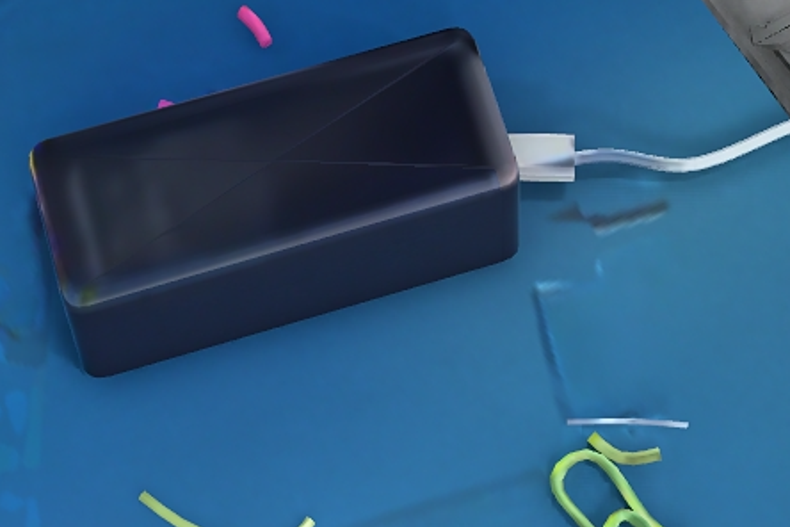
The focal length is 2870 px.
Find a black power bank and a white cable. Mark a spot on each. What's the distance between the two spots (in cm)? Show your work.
Black power bank: at (232, 210), depth ≈ 78.7 cm
White cable: at (580, 157), depth ≈ 82.6 cm
Offset across the image ≈ 9.8 cm
Depth offset = 82.6 − 78.7 = 3.9 cm
Straight-line distance = √(offset across the image² + depth offset²) = √(9.8² + 3.9²) = 10.5 cm
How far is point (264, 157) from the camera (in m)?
0.794
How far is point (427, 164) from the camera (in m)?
0.794
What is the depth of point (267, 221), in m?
0.785
